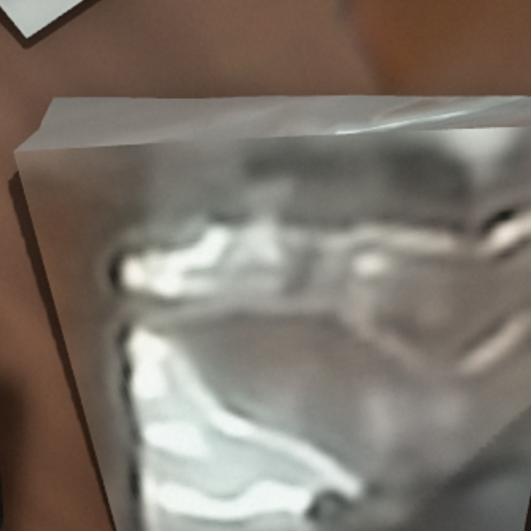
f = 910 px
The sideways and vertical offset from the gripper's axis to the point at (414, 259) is 0.007 m right and 0.013 m up.
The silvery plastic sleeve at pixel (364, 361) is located 0.008 m from the end effector's fingertips.
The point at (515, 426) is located 0.020 m from the end effector's fingertips.
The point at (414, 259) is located 0.016 m from the end effector's fingertips.
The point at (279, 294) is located 0.012 m from the end effector's fingertips.
